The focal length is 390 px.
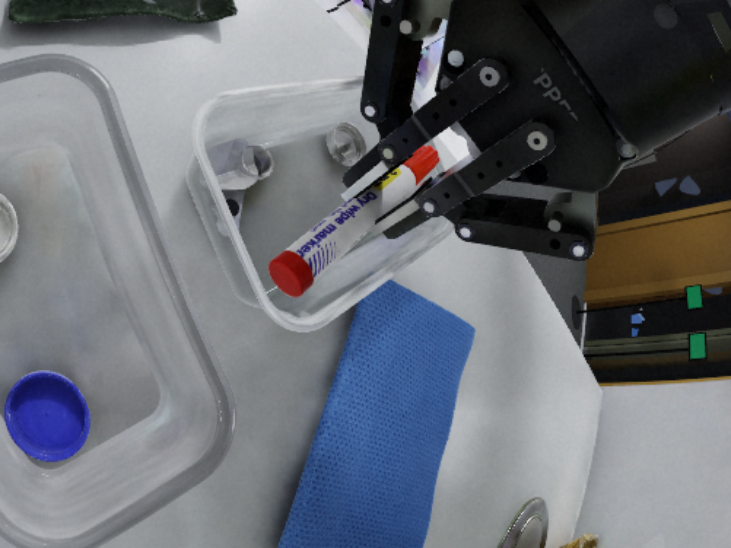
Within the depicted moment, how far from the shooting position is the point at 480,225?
15.4cm

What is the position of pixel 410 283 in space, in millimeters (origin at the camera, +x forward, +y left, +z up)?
(310, -36, -8)

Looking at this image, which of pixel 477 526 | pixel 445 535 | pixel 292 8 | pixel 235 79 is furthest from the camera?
pixel 477 526

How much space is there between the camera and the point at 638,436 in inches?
25.60

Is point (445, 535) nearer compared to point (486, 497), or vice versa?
point (445, 535)

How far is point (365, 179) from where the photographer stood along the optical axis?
17.6 cm

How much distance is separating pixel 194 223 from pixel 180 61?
0.102 m

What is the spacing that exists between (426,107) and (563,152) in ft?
0.166

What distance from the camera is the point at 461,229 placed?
158 millimetres

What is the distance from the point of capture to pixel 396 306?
0.870 ft

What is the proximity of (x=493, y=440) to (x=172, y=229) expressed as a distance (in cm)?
37.3

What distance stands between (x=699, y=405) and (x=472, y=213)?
83.7cm

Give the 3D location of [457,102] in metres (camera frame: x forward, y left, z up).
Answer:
(0.123, -0.032, 0.058)

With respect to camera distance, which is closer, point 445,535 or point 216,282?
point 216,282

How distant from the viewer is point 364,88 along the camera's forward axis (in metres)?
0.144

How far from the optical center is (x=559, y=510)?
553mm

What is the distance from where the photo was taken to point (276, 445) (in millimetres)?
209
